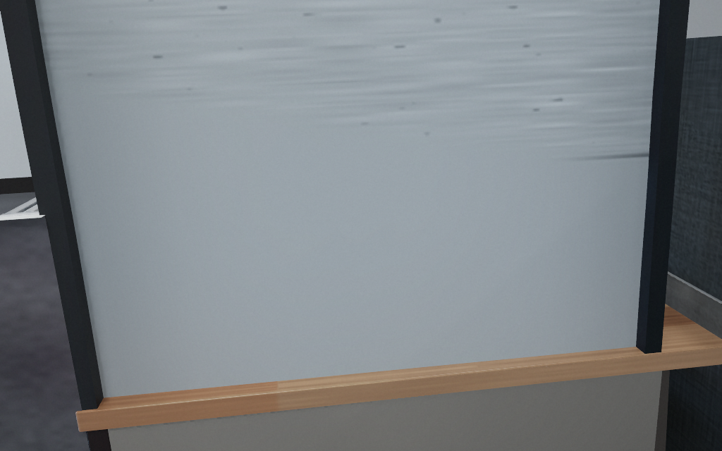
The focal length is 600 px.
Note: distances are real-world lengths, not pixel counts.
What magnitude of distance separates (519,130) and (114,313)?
24.5 cm

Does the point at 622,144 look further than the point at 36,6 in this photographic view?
Yes

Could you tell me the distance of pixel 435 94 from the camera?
1.048 ft

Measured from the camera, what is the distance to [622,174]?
13.51 inches

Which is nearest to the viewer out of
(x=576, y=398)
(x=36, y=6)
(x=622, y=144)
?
(x=36, y=6)

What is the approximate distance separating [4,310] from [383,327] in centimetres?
20.3

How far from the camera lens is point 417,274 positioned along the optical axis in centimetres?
34.4

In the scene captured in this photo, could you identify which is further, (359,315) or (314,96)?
(359,315)

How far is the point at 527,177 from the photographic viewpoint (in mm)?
337

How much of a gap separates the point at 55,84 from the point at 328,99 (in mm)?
136

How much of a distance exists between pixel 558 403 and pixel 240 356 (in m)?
0.19

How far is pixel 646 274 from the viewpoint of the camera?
35.5 centimetres

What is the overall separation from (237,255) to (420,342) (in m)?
0.12

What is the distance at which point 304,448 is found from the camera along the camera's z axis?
352 mm

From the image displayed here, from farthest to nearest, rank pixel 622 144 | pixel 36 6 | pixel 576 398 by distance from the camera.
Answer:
pixel 576 398 > pixel 622 144 > pixel 36 6

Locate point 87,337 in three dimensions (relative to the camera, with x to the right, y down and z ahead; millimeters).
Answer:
(-148, 60, 323)

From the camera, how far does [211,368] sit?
13.57 inches

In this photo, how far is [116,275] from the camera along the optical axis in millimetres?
325

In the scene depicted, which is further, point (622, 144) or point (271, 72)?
point (622, 144)

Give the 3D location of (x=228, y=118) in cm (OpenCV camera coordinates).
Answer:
(-6.9, -5.5, 31.0)

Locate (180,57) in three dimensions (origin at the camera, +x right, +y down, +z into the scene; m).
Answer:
(-0.091, -0.084, 0.300)

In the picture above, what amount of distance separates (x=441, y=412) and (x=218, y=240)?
0.544 ft

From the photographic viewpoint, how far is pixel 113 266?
32.3 centimetres
